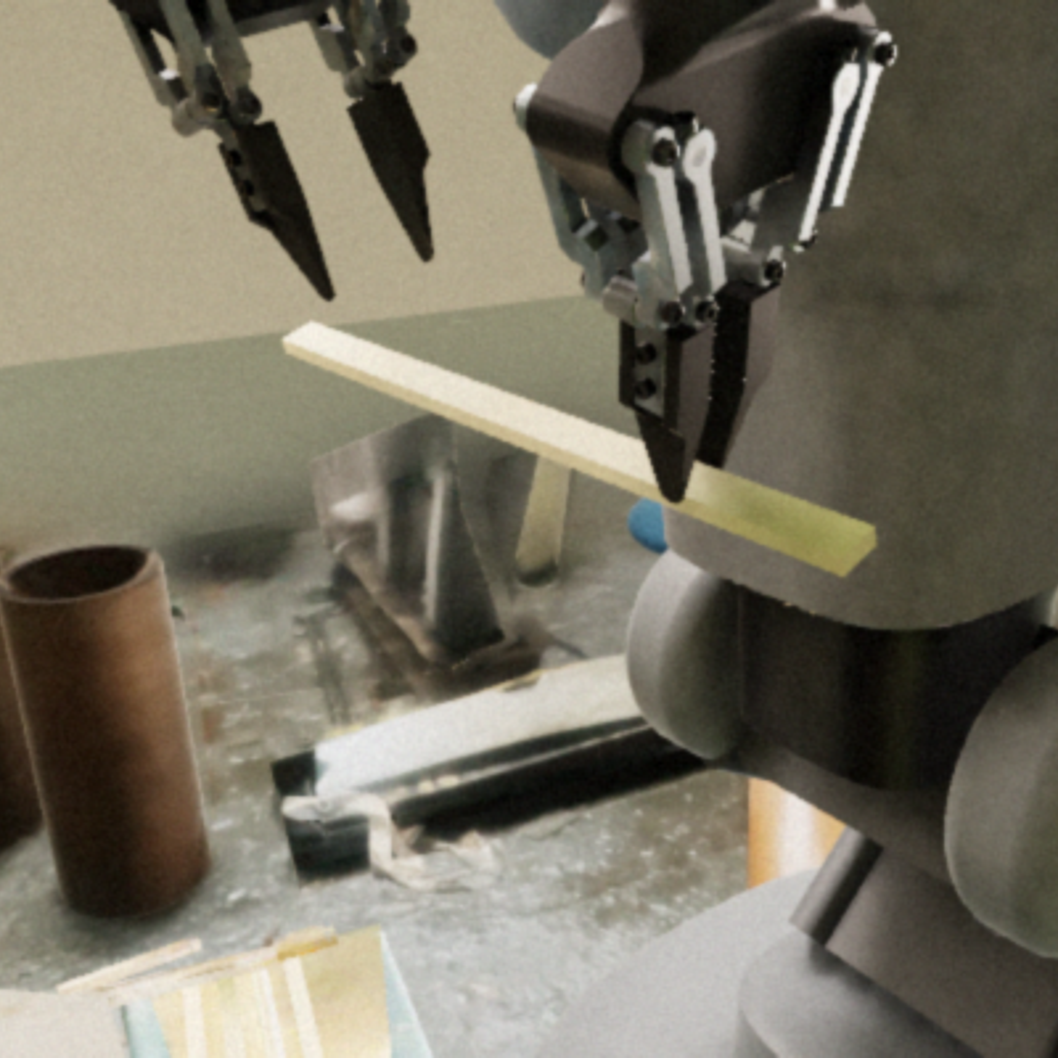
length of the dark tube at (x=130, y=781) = 441 mm
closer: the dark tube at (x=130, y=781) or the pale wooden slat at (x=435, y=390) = the pale wooden slat
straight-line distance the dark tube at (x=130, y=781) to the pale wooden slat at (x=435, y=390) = 1101 mm
